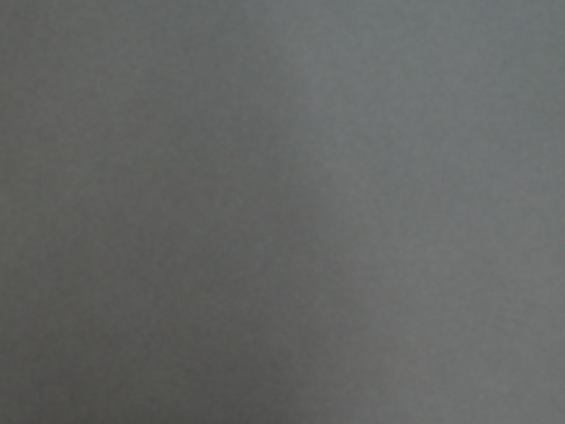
<question>From the camera's point of view, is the point at (440, 3) more than 37 cm away? (Y/N)</question>
<answer>N</answer>
<question>Camera distance of the point at (330, 260)?</question>
<answer>Approximately 17.6 cm</answer>
<question>What depth would a depth sensor at the camera report for the point at (44, 152)?</question>
<answer>Approximately 17.4 cm</answer>
<question>Estimate how far the point at (314, 235) lies from the point at (504, 286) in the physical scene.</question>
<answer>Approximately 2.7 cm</answer>
<question>camera to the point at (319, 93) distance pls</question>
<answer>Approximately 17.5 cm</answer>
